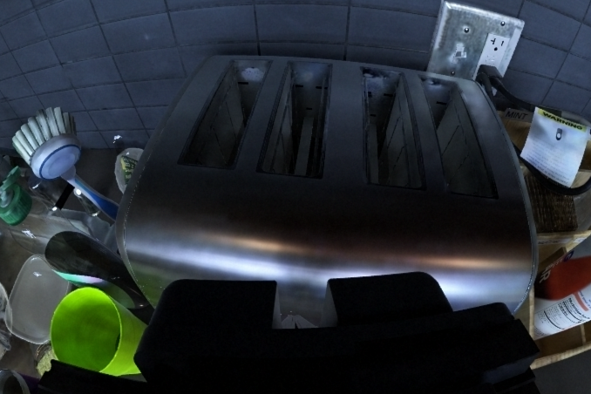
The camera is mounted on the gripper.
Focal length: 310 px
side offset from the gripper to the tagged power cord located at column 564, row 142 (cm): right by 26.7
the tagged power cord located at column 564, row 142 offset above or below gripper aim (wrist camera) (cm): up by 7.8
the socket located at column 461, row 44 distance (gripper tips) (cm): 32.5
claw tip to the white dish brush located at column 58, row 153 distance (cm): 20.5
pixel column 241, row 18 relative offset (hand frame) (cm): left by 5.0, up by 16.4, forward by 24.0
in-plane offset from the gripper axis to pixel column 89, row 0 (cm): left by 23.6, up by 21.1
